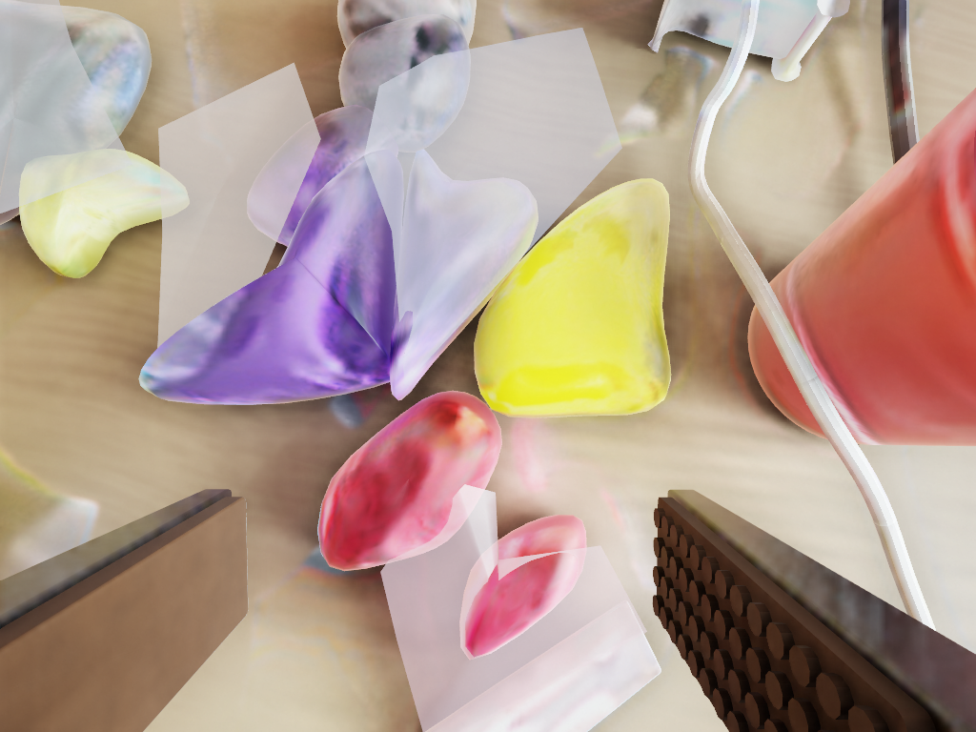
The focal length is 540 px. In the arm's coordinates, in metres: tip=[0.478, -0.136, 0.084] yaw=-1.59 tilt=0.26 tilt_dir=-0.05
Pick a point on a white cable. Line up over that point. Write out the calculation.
White cable: pixel (705, 202)
Going straight down, the gripper lands at: (455, 532)
Error right in the image ≈ 0.058 m
Error up in the image ≈ 0.073 m
Image right, in the arm's axes = (cos(yaw), sin(yaw)) = (cos(-1.59), sin(-1.59)) = (-0.019, -1.000)
Image up, in the arm's axes = (-sin(yaw), cos(yaw)) = (1.000, -0.019)
Move = error right · image right + error up · image up = 0.058 · (-0.019, -1.000) + 0.073 · (1.000, -0.019) = (0.072, -0.059) m
Target = tip + move = (0.478, -0.136) + (0.072, -0.059) = (0.550, -0.195) m
Length of the move = √(0.072² + (-0.059)²) = 0.093 m
Lined up already (within 0.02 m)? 0.093 ≥ 0.02, so no
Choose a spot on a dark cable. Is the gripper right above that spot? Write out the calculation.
Dark cable: pixel (903, 73)
Going straight down, the gripper lands at: (455, 532)
Error right in the image ≈ 0.115 m
Error up in the image ≈ 0.112 m
Image right, in the arm's axes = (cos(yaw), sin(yaw)) = (cos(-1.59), sin(-1.59)) = (-0.019, -1.000)
Image up, in the arm's axes = (-sin(yaw), cos(yaw)) = (1.000, -0.019)
Move = error right · image right + error up · image up = 0.115 · (-0.019, -1.000) + 0.112 · (1.000, -0.019) = (0.110, -0.117) m
Target = tip + move = (0.478, -0.136) + (0.110, -0.117) = (0.588, -0.253) m
Length of the move = √(0.110² + (-0.117)²) = 0.161 m
Lined up (within 0.02 m)? 0.161 ≥ 0.02, so no
